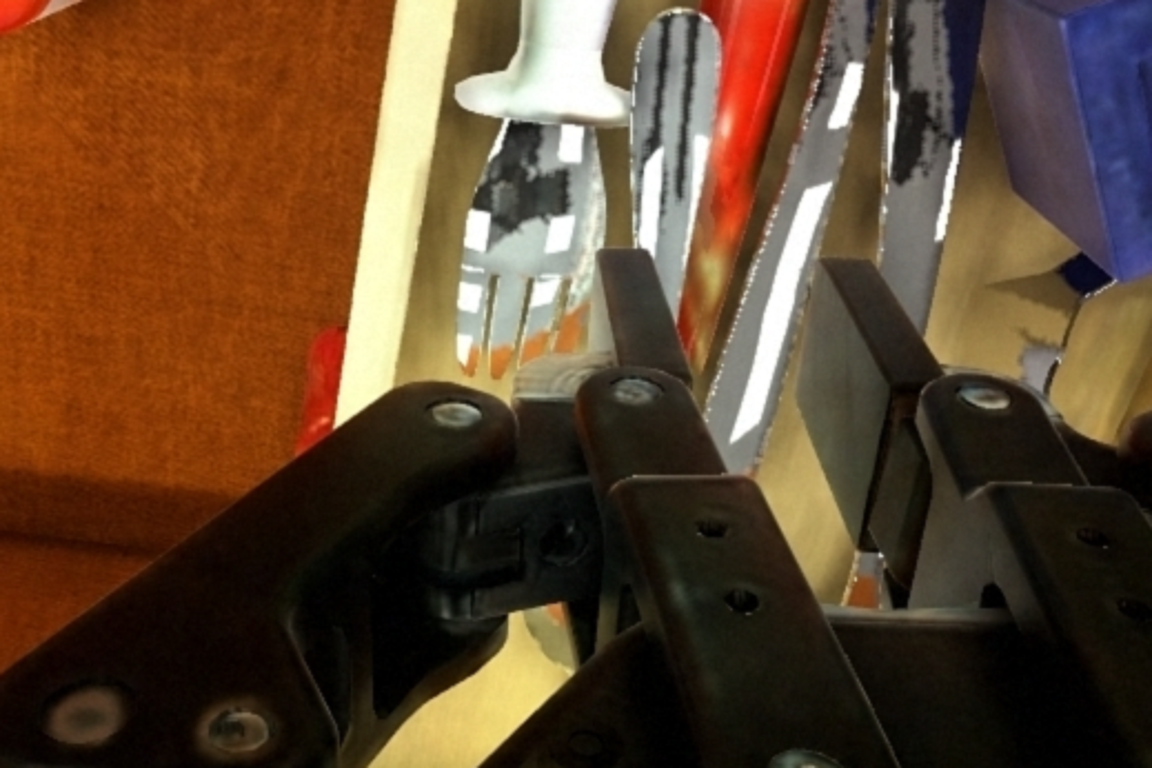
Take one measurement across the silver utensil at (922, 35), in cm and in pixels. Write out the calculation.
Physical size ≈ 1.4 cm
Opposite edges: (888, 33), (980, 41)
Size in the image = √((980 − 888)² + (41 − 33)²) = 92 px
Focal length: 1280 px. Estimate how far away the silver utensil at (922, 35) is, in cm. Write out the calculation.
Distance from the camera = focal length × physical size / size in the image = 1280 × 1.4 / 92 = 19.5 cm
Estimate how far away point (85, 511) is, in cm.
41.0
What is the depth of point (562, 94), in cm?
20.6
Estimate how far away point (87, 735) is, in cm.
8.2
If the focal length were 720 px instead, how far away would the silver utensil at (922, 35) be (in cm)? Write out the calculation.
Distance from the camera = focal length × physical size / size in the image = 720 × 1.4 / 92 = 11.0 cm
